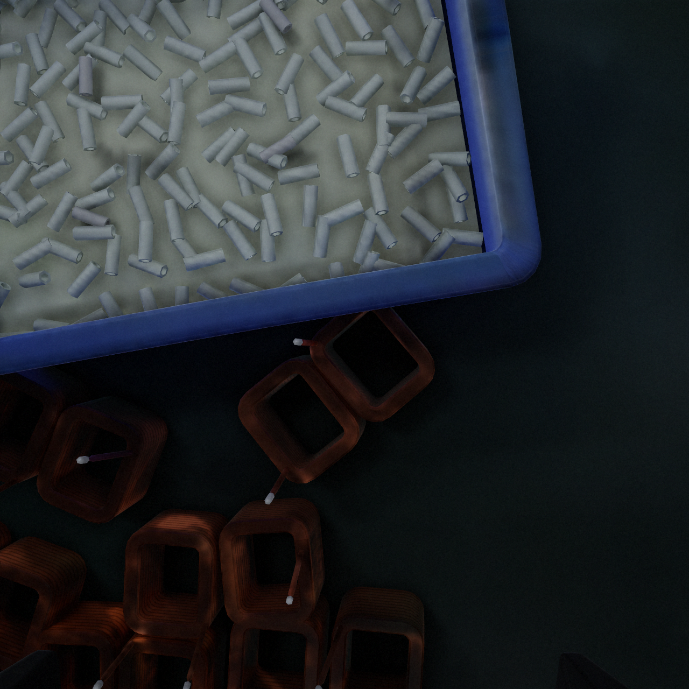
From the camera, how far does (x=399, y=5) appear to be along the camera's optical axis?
0.18 meters

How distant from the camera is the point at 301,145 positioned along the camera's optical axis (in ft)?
0.60

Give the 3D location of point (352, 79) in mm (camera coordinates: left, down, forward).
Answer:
(-2, -64, 179)

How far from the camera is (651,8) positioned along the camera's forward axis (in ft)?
0.68

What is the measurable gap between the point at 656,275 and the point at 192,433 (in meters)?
0.14

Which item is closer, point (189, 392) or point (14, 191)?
point (14, 191)

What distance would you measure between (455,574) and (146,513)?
0.10m

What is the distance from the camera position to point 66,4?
0.621ft

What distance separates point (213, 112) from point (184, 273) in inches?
1.60

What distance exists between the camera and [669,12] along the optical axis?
0.21 meters

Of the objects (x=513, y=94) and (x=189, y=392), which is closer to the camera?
(x=513, y=94)

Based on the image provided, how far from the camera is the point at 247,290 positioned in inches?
7.24

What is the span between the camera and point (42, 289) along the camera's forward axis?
7.56 inches

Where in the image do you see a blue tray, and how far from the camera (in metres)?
(507, 167), 0.158 metres

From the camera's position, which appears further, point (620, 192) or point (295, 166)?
point (620, 192)

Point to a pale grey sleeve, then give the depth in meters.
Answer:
[269,11], 0.178 meters

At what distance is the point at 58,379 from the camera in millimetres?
218

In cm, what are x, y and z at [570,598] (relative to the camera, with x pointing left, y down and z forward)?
(-6.6, 7.4, 21.5)

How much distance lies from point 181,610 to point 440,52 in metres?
0.17
